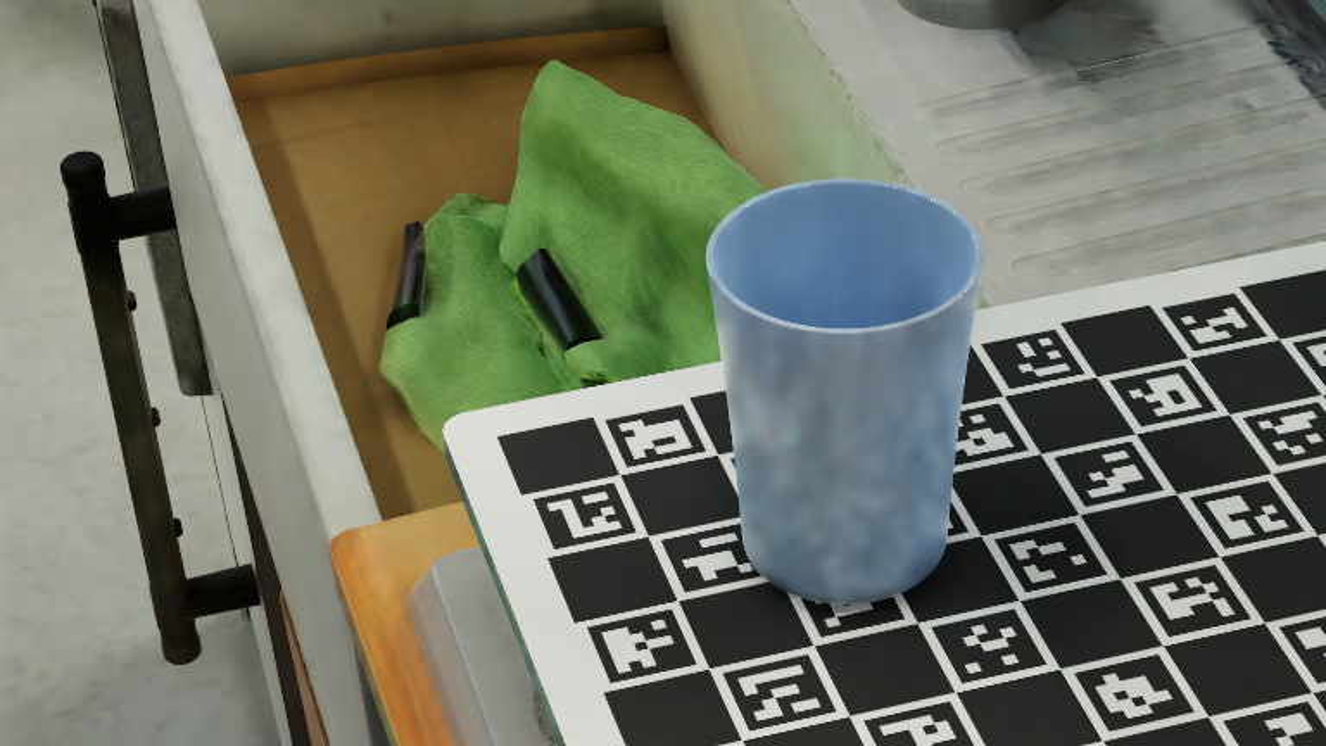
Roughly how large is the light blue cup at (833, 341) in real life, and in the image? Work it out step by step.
Actual size ≈ 7.7 cm
Edge pixels: (800, 597), (854, 179)
Size in the image = √((854 − 800)² + (597 − 179)²) = 421 px
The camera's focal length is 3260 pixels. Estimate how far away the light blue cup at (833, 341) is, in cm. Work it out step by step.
Depth = focal length × actual size / size in the image = 3260 × 7.7 / 421 = 59.6 cm
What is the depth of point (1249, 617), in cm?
59.7
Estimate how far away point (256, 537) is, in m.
1.13
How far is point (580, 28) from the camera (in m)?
1.03
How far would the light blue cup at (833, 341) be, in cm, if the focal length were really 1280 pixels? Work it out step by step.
Depth = focal length × actual size / size in the image = 1280 × 7.7 / 421 = 23.4 cm
